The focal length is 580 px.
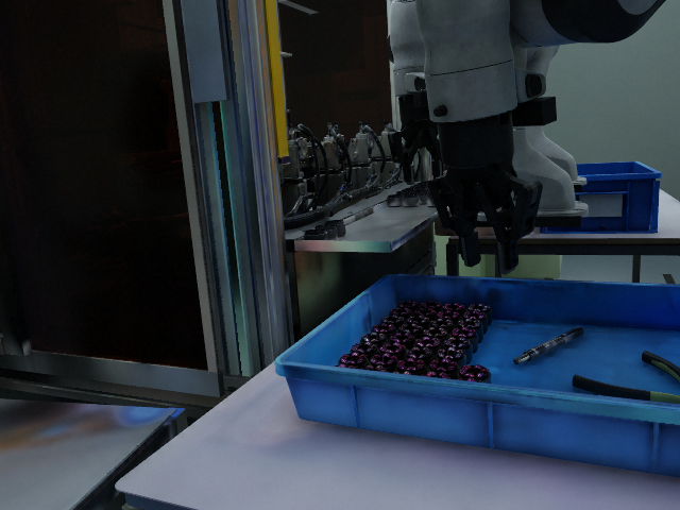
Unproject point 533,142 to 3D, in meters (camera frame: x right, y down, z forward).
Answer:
(0.447, -0.258, 1.330)

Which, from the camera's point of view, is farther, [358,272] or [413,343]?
[358,272]

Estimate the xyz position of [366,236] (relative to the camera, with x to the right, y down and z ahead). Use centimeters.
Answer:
(4.1, -3.0, 91.8)

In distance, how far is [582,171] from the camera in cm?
183.6

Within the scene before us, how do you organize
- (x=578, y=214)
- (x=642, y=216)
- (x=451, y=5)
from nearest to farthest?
(x=451, y=5)
(x=578, y=214)
(x=642, y=216)

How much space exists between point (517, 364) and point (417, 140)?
551 mm

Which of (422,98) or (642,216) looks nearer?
(422,98)

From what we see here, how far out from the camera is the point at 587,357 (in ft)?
2.271

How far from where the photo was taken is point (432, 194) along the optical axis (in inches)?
26.12

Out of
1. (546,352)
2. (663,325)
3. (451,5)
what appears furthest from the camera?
(663,325)

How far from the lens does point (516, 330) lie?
795 millimetres

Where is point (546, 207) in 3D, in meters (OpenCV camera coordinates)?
(0.332, -0.076, 0.926)

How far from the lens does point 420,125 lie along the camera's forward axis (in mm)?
1111

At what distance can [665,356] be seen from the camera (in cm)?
68.0

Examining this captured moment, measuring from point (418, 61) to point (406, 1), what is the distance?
0.107 m

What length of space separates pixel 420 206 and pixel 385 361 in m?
0.597

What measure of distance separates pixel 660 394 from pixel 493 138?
29.9 centimetres

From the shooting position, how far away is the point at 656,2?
19.53 inches

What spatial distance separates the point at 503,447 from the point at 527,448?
2.1 centimetres

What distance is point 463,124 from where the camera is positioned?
56.5 centimetres

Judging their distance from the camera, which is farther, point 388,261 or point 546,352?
point 388,261

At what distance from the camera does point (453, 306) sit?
85.4 centimetres

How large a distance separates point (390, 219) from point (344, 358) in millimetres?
450
